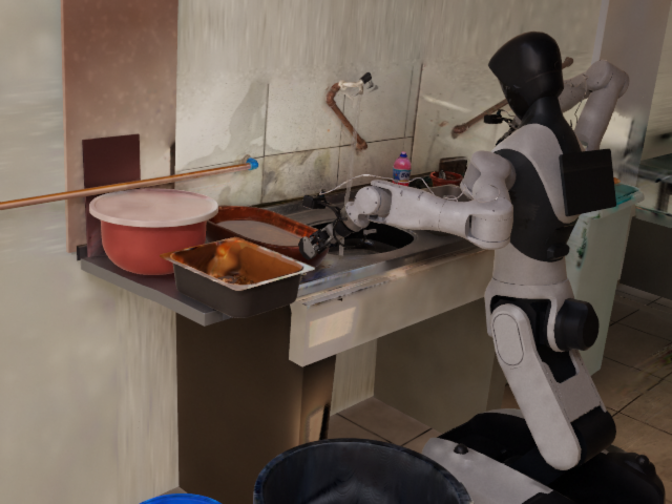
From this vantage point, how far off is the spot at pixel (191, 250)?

about 2.40m

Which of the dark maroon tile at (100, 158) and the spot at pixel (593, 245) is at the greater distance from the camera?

the spot at pixel (593, 245)

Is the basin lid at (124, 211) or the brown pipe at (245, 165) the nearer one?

the basin lid

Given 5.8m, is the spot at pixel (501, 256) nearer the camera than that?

yes

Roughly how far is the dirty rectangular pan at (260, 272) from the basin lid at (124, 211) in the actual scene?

about 0.40m

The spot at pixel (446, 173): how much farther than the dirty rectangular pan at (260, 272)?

about 1.04m

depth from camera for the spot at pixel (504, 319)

about 2.67m

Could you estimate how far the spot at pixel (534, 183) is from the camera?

about 2.51m

